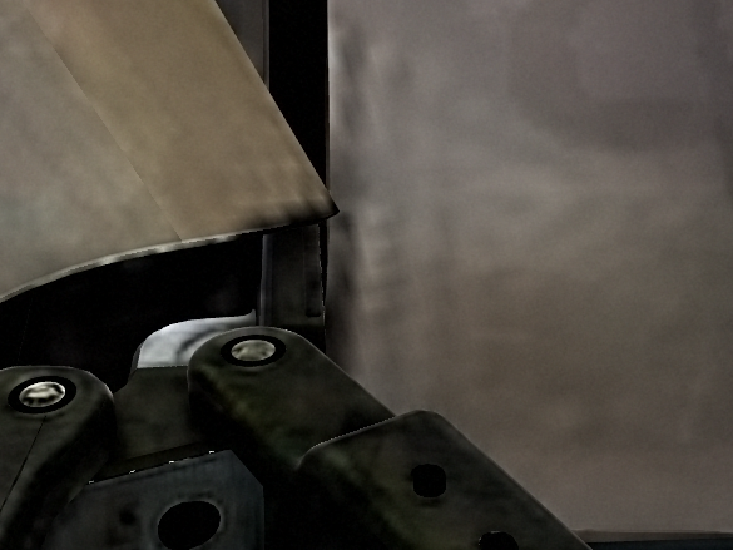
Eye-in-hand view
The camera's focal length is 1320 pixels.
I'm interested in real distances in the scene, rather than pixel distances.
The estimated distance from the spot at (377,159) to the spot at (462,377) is 1.0 inches.
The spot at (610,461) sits 5.8 inches from the camera.
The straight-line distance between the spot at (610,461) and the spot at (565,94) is 1.6 inches.
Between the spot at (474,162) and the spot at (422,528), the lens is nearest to the spot at (422,528).
